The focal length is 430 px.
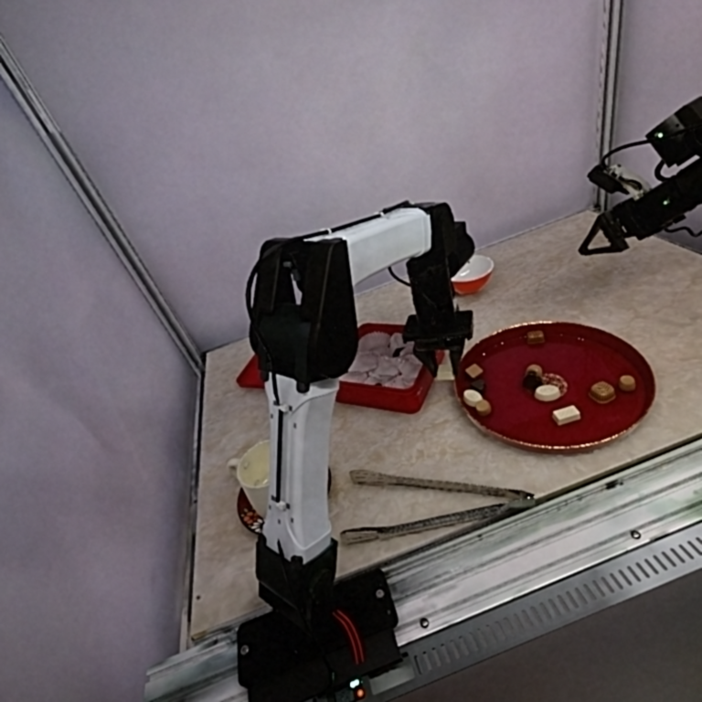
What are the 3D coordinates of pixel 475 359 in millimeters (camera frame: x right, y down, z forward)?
(240, 17, 825)

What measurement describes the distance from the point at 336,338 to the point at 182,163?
29.79 inches

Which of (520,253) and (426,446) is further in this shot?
(520,253)

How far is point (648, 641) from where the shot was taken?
0.436m

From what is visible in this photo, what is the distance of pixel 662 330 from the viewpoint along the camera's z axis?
29.98 inches

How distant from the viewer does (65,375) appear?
2.030 feet

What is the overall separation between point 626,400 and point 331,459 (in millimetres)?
479

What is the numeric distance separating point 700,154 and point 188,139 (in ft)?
2.938

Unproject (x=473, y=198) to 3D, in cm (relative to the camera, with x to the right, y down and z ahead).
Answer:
(32.6, -40.4, 113.8)

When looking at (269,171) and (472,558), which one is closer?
(472,558)

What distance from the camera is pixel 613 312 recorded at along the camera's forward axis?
0.832 m

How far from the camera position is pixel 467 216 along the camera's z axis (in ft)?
3.807

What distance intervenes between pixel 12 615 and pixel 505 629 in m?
0.500

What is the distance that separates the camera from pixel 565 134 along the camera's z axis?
3.621ft

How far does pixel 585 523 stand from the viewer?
0.552 metres

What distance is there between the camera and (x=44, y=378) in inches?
22.51
